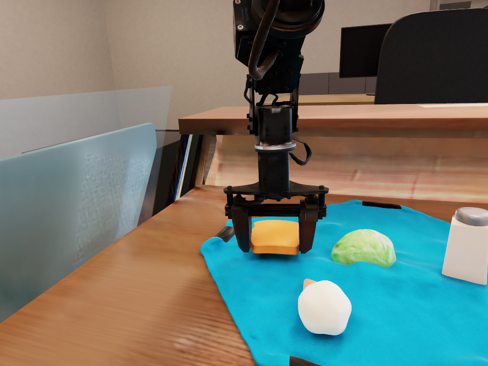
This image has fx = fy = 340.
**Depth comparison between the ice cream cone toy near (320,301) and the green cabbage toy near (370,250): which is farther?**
Comparing how far the ice cream cone toy near (320,301) and the green cabbage toy near (370,250) are from the camera, the farther is the green cabbage toy.

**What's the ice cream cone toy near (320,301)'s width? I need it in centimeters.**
The true width of the ice cream cone toy near (320,301) is 3.8 centimeters.

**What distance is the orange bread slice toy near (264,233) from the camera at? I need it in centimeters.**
The orange bread slice toy near (264,233) sits 36.9 centimeters from the camera.

